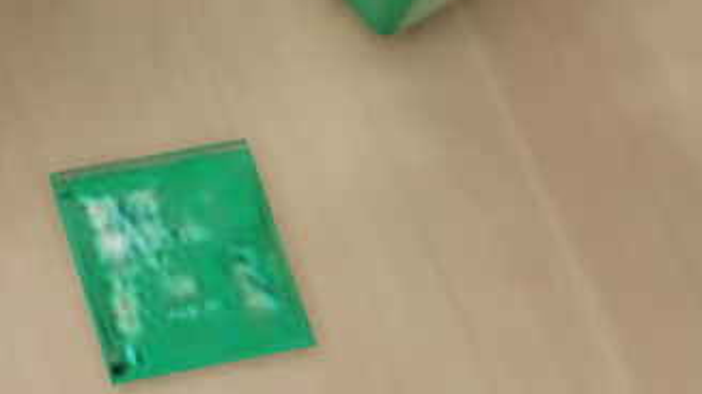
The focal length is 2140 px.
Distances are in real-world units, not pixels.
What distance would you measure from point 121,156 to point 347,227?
0.339ft

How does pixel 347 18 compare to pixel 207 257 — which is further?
pixel 347 18

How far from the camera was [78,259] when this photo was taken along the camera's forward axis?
895mm

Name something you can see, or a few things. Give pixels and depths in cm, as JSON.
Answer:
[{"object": "flat green square", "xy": [197, 231], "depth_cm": 90.9}]

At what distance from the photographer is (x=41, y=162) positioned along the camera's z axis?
91.5cm

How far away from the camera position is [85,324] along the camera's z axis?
2.905ft

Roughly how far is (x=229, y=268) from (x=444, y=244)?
10.0 cm

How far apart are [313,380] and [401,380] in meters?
0.038

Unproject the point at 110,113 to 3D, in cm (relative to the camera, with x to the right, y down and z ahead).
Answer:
(-10.5, -3.7, 93.4)

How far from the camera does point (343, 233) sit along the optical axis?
3.061 ft

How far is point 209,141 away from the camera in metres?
0.939

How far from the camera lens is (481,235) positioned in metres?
0.948

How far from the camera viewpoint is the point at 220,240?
0.910 meters

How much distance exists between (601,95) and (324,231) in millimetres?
157

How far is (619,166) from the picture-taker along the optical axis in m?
0.981

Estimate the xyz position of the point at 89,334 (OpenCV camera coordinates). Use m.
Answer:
(-0.108, 0.057, 0.884)
